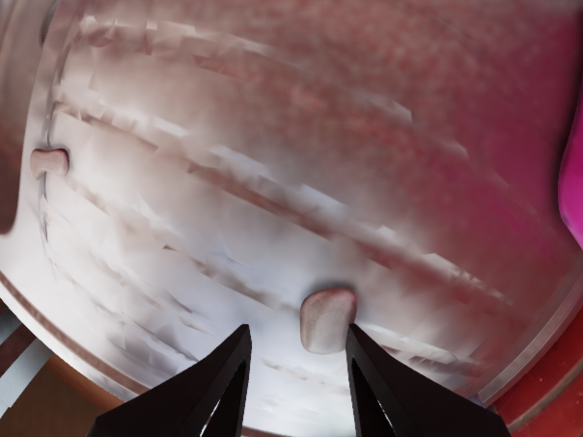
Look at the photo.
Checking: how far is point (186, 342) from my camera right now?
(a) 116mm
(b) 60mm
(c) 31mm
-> a
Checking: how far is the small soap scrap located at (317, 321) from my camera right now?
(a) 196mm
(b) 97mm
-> b
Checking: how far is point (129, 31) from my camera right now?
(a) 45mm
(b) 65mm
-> b
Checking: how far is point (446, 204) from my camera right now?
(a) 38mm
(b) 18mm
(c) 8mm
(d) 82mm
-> d
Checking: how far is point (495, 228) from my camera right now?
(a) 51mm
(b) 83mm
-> b
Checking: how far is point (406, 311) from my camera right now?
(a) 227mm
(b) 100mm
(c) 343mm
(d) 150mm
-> b
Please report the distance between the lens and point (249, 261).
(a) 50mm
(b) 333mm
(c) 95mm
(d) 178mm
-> c
